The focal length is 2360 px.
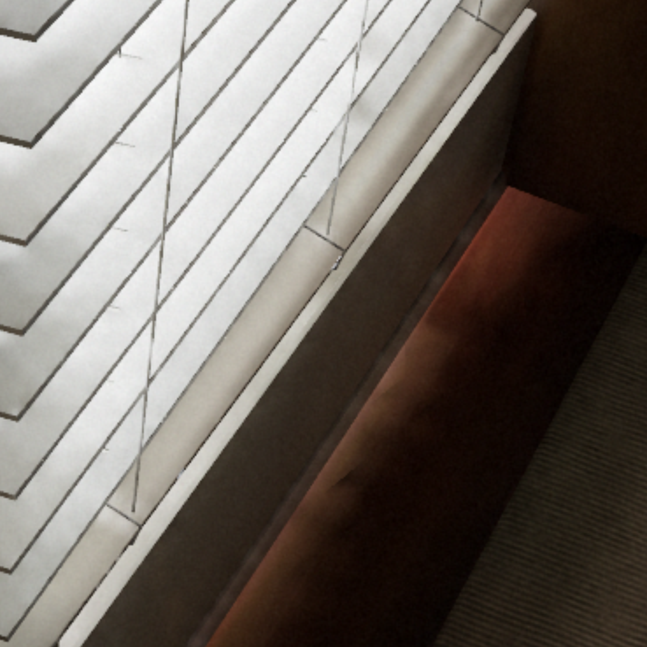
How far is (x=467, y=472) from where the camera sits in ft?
6.097

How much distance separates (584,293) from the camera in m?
2.016

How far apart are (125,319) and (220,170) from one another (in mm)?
112

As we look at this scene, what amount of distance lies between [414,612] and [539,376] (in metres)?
0.277

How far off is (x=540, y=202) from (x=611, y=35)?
0.647 ft

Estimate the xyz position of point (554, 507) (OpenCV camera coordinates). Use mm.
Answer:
(179, 142, 1828)

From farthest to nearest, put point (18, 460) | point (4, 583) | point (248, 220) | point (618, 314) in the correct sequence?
point (618, 314), point (248, 220), point (4, 583), point (18, 460)

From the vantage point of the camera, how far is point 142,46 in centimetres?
91.4

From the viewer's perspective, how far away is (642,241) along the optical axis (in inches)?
81.47

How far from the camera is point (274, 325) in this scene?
1.183m

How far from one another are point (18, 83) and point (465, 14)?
1.987ft

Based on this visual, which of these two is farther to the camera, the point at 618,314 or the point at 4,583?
the point at 618,314

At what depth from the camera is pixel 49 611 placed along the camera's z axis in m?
1.032

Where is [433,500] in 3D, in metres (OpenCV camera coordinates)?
(0.086, 0.138, 1.835)

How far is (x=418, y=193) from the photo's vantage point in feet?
5.964

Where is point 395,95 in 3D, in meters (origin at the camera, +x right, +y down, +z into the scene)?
(0.038, -0.122, 1.272)

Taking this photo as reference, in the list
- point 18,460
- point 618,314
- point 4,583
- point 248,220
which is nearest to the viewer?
point 18,460

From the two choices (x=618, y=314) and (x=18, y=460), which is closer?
(x=18, y=460)

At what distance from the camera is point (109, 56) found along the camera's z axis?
83.2cm

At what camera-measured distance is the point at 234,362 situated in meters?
1.159

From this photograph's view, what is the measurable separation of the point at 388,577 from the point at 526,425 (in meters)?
0.202

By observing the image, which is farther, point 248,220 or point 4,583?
point 248,220

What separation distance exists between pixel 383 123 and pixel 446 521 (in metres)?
0.583
